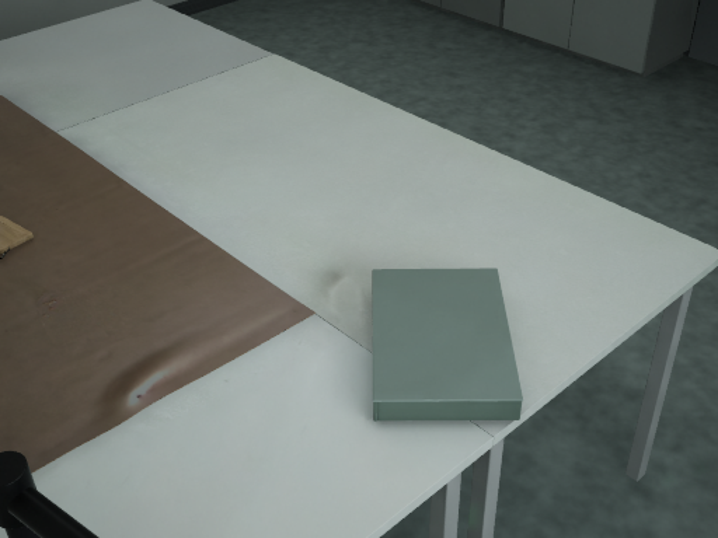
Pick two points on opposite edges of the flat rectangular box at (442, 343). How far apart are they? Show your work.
Actual span: about 25.9 cm
Edge pixels: (373, 345), (511, 343)
Span in the image = sqrt((511 - 373)^2 + (345 - 343)^2) = 138 px
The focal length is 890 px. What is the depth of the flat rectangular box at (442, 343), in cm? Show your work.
Distance from the camera = focal length * actual span / span in the image = 890 * 25.9 / 138 = 167.0 cm
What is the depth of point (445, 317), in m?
1.723
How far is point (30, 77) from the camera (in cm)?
282.5
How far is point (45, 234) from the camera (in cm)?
208.7
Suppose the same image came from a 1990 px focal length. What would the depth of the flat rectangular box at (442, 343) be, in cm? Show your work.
Distance from the camera = focal length * actual span / span in the image = 1990 * 25.9 / 138 = 373.5 cm
